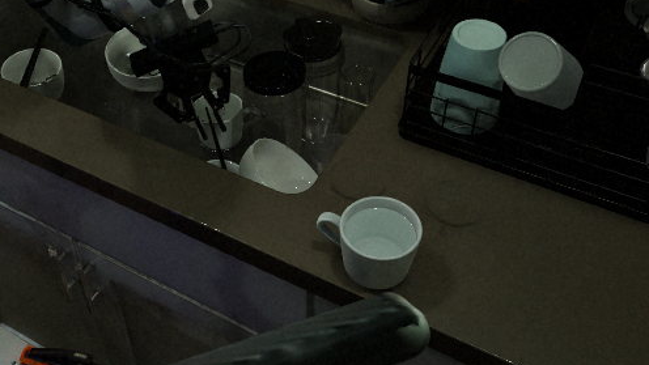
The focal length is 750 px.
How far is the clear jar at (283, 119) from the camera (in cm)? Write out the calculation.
Actual size ≈ 8.6 cm
Endpoints: (251, 123), (306, 117)
Size in the image = sqrt((306 - 251)^2 + (123 - 117)^2) = 55 px
Depth = focal length * actual size / size in the image = 750 * 8.6 / 55 = 117.3 cm
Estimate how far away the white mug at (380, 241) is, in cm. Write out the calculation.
Actual size ≈ 9.9 cm
Endpoints: (354, 202), (404, 277)
Size in the image = sqrt((404 - 354)^2 + (277 - 202)^2) = 90 px
Depth = focal length * actual size / size in the image = 750 * 9.9 / 90 = 82.5 cm
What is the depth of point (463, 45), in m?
0.93
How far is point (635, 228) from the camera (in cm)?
90.2
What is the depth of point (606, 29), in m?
1.18
